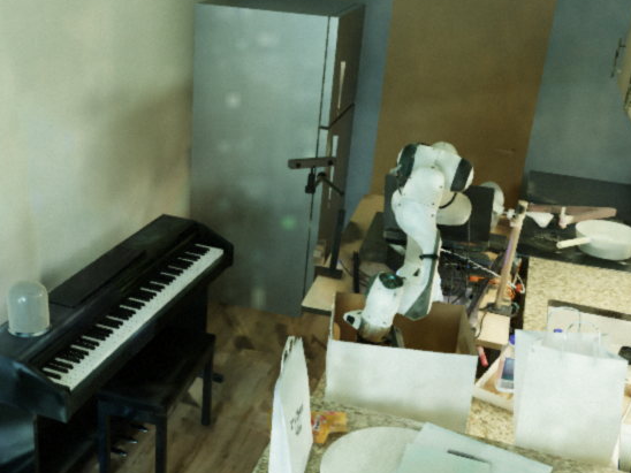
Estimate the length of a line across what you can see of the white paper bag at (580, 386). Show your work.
True size ≈ 27.6 cm
Edges: (513, 379), (623, 391)
Apparent size = √((623 - 513)² + (391 - 379)²) = 111 px
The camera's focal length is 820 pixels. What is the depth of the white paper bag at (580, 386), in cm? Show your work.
Depth = focal length · true size / apparent size = 820 · 27.6 / 111 = 203.9 cm
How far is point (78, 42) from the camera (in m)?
3.184
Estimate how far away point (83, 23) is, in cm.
319.2
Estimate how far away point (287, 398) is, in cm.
175.3
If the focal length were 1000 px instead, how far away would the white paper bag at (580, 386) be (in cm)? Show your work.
Depth = focal length · true size / apparent size = 1000 · 27.6 / 111 = 248.6 cm
